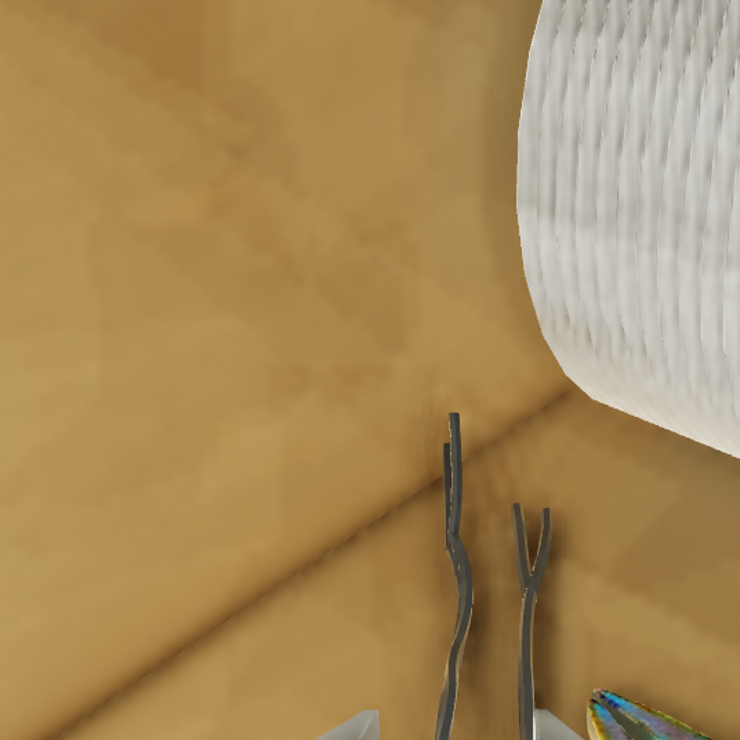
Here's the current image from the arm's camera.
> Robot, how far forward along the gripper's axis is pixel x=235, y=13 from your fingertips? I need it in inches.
About 4.9 inches along the axis.
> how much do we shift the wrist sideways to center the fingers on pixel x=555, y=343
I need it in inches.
From here, 0.8 inches to the right.
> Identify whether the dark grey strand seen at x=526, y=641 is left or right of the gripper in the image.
Confirmed: right.
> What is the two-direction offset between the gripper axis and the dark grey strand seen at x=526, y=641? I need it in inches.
Move 0.5 inches to the right and 1.4 inches down.
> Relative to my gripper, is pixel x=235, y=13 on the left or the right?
left
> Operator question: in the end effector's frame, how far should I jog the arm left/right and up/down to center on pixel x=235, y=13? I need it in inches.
To line the gripper up with pixel x=235, y=13 in its own frame, it should move 2.1 inches to the left and 4.5 inches up.
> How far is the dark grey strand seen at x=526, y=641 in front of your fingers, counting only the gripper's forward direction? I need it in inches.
Approximately 5.6 inches.
